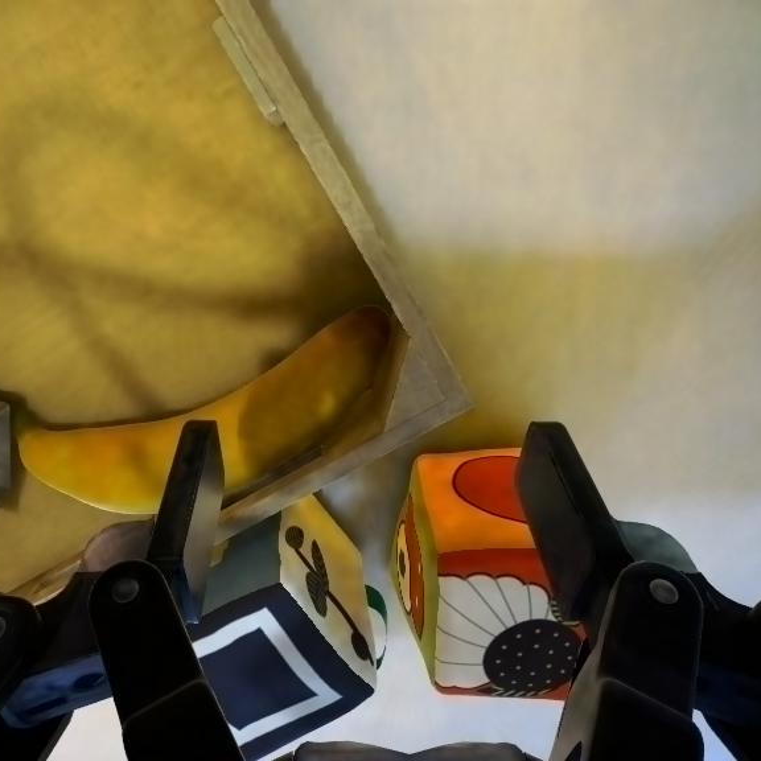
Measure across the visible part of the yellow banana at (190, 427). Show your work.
True size ≈ 15.8 cm
Edge pixels: (30, 471), (373, 378)
Apparent size = √((373 − 30)² + (471 − 378)²) = 355 px
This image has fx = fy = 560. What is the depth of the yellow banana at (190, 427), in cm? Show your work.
Distance = focal length × true size / apparent size = 560 × 15.8 / 355 = 24.9 cm
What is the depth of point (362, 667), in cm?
23.1
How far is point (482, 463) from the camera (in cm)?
26.6
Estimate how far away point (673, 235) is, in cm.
24.7
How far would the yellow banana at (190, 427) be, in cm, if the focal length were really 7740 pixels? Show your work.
Distance = focal length × true size / apparent size = 7740 × 15.8 / 355 = 344.5 cm
